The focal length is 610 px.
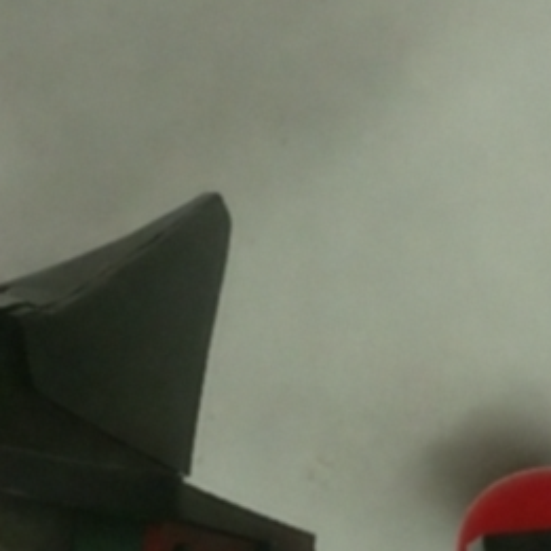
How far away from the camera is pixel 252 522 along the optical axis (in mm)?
46

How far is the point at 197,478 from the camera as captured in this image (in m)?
0.32

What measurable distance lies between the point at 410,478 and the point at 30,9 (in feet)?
0.96

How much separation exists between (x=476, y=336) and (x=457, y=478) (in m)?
0.08

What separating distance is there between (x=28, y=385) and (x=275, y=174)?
7.61 inches

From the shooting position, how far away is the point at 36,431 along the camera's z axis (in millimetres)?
82

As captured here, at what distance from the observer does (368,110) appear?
0.24 meters

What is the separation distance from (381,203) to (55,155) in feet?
0.52

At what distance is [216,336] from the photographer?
289mm

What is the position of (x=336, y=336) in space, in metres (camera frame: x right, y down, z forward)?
(0.027, 0.027, 0.274)

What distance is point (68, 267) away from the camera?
0.10m

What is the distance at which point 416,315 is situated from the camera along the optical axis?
0.860 feet

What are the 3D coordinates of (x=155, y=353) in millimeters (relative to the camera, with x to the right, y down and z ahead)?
(-23, 15, 116)

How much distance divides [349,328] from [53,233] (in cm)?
15.2

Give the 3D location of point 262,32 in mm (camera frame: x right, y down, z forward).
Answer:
(-8, -101, 244)

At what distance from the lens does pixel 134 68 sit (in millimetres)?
264

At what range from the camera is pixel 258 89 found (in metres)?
0.25
